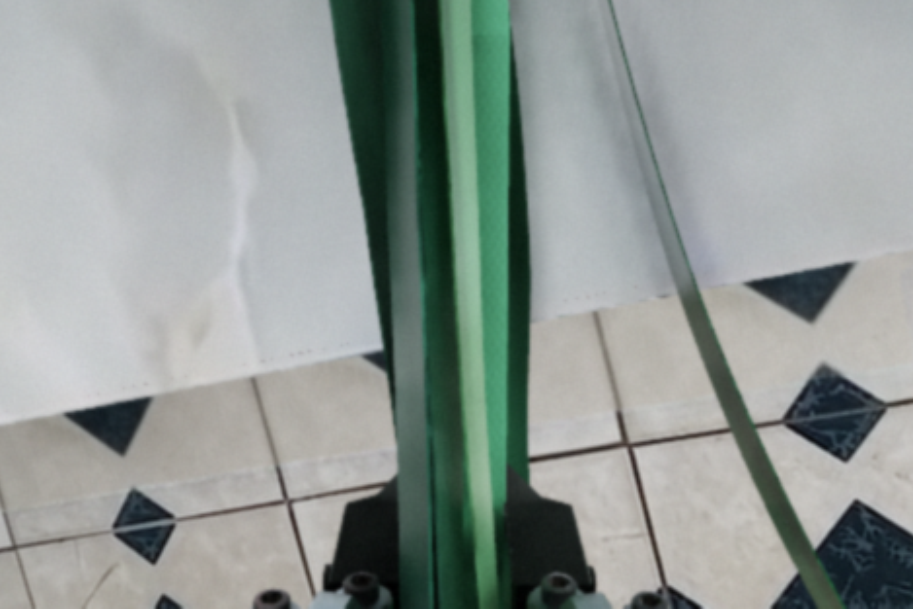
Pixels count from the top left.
From the tips of the fingers, how far forward along the approach axis is the spot at pixel <514, 279>? Reply in plain English.
Approx. 2.6 centimetres.

What's the left-right separation from the fingertips to the spot at pixel <514, 279>? Reply in plain English.
It comes to 1.4 centimetres to the right.

Quick one: lateral offset from the jaws to the spot at pixel <620, 86>? Reply in plain English.
3.7 centimetres to the right to line up with the spot at pixel <620, 86>.

How far ahead of your fingertips is the spot at pixel <620, 86>, counting only the way the gripper faces? Reply in plain English.
Looks like 2.1 centimetres.

How far do I shift left or right to line up with the spot at pixel <512, 259>? Reply in plain English.
1.4 centimetres to the right to line up with the spot at pixel <512, 259>.

How far must you still advance to be level with the spot at pixel <512, 259>? Reply in plain English.
2.7 centimetres forward.

